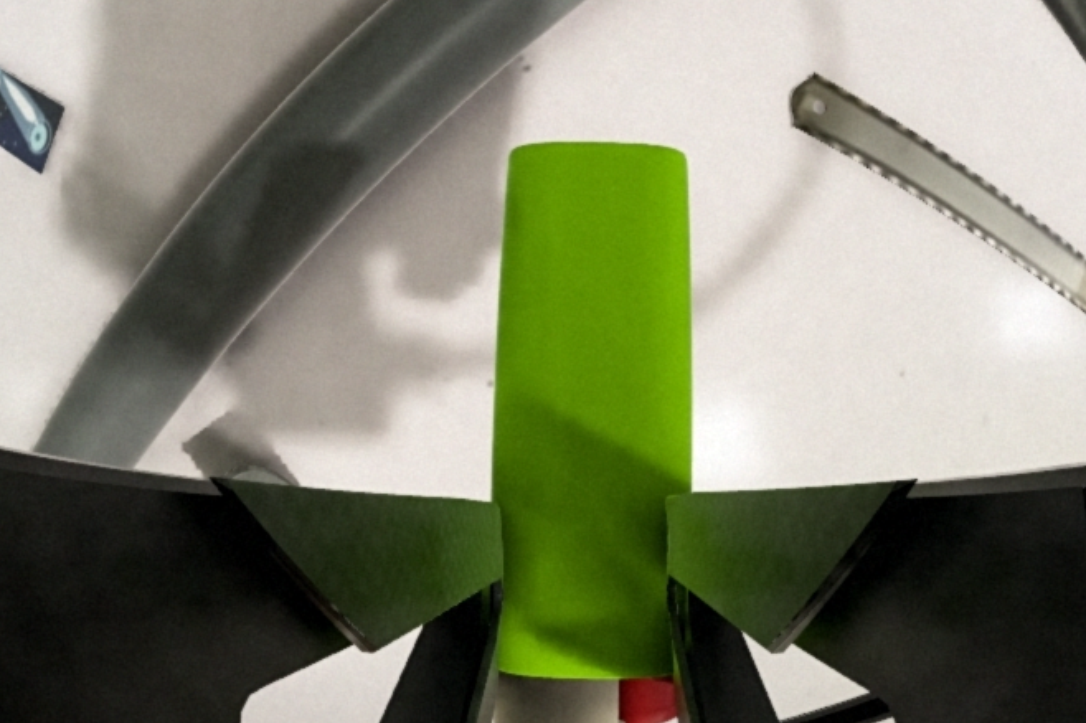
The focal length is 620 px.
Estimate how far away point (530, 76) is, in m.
0.162
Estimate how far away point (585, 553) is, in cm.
6.6
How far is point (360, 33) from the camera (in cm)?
12.9
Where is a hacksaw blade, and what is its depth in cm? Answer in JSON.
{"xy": [961, 197], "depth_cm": 17.5}
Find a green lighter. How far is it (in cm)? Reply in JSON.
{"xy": [573, 596], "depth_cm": 6.5}
